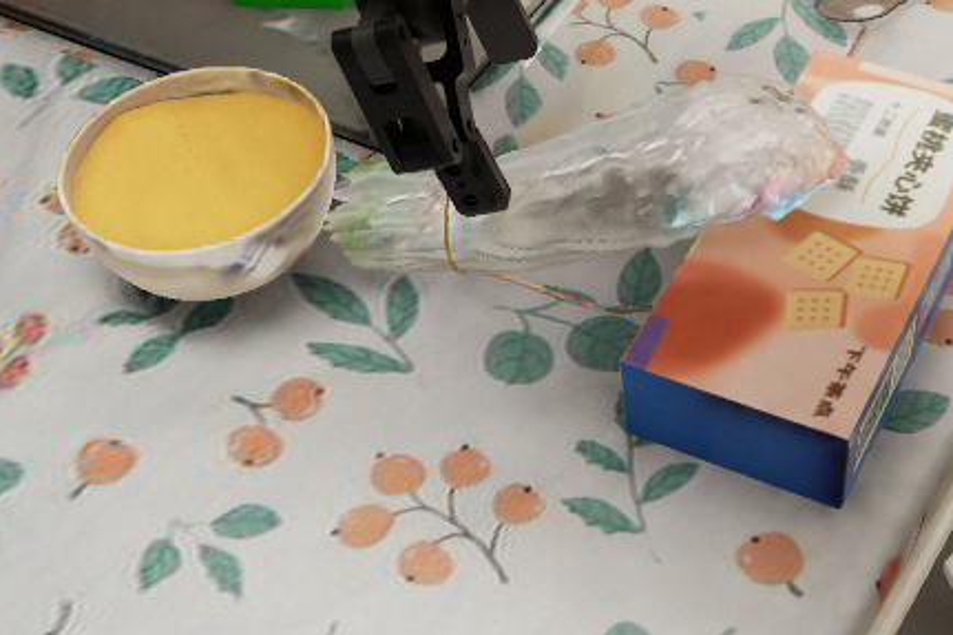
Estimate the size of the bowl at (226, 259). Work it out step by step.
True size ≈ 11.8 cm
Opposite edges: (68, 218), (333, 152)
Apparent size = √((333 − 68)² + (218 − 152)²) = 273 px
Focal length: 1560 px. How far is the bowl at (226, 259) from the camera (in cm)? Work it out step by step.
Distance = focal length × true size / apparent size = 1560 × 11.8 / 273 = 67.4 cm
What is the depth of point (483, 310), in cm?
68.5
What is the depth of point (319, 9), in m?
0.808
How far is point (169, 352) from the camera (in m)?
0.680
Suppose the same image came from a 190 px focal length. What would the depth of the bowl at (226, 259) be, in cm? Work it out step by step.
Distance = focal length × true size / apparent size = 190 × 11.8 / 273 = 8.2 cm
